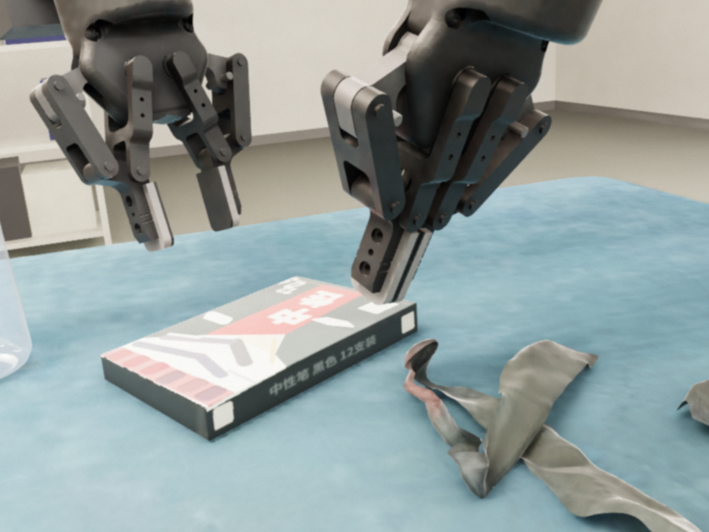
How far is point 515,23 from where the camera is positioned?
0.261 metres

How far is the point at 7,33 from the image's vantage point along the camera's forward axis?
444 mm

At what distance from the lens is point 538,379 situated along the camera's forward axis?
331 millimetres

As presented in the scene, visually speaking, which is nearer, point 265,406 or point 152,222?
point 265,406

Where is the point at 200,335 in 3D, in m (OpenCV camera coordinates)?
(-0.082, 0.037, 0.401)

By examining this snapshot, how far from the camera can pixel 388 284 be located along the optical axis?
0.327 metres

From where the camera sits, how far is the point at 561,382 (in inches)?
13.29

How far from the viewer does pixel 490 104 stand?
30.3 centimetres

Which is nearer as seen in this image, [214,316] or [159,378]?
[159,378]

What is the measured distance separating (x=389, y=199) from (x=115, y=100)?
0.198 m

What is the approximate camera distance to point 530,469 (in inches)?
11.65

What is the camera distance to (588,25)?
0.908ft

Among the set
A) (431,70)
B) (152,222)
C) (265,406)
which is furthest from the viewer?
(152,222)

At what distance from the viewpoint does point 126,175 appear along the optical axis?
0.412 m

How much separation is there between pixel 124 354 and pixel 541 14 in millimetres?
256

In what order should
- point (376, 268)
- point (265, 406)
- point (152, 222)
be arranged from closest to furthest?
1. point (376, 268)
2. point (265, 406)
3. point (152, 222)

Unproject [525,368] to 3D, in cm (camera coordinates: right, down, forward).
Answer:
(7.5, 4.5, 33.8)

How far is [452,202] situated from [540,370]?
0.278 ft

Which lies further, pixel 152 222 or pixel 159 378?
pixel 152 222

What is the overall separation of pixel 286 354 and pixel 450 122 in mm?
145

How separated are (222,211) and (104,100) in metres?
0.093

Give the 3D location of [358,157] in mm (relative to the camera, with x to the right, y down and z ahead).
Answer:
(2, -40, 280)

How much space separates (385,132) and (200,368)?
0.516 feet
